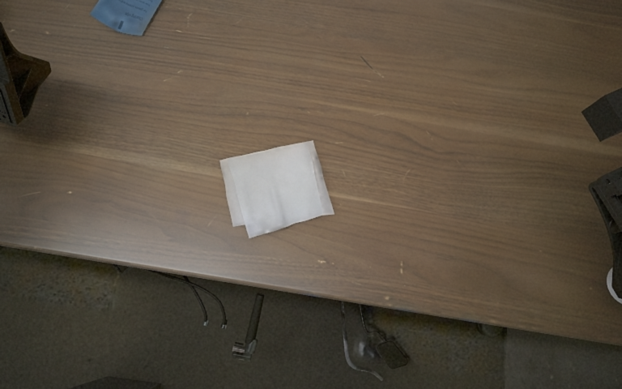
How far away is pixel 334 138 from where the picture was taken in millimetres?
543

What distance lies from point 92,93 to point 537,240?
0.52m

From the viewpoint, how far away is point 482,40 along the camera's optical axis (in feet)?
1.94

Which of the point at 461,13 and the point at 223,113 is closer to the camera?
the point at 223,113

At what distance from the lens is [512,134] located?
0.56m

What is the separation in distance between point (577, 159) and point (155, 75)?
0.50 meters

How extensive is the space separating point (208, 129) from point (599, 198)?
0.38 metres

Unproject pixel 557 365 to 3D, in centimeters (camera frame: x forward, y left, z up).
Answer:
(110.5, -57.0, -39.4)

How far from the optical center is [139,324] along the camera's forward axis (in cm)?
129.8

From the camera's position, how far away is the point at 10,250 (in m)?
1.32

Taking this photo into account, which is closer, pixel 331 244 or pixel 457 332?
pixel 331 244

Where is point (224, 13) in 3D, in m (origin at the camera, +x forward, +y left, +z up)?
(0.575, 0.104, 0.218)

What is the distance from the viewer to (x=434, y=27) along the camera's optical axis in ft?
1.94

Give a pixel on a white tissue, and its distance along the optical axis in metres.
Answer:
(284,180), 0.522 metres

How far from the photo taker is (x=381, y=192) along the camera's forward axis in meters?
0.53

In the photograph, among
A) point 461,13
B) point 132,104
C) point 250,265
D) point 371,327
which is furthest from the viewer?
point 371,327

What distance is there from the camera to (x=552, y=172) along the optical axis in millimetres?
552

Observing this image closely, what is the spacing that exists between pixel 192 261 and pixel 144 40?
26.7 centimetres
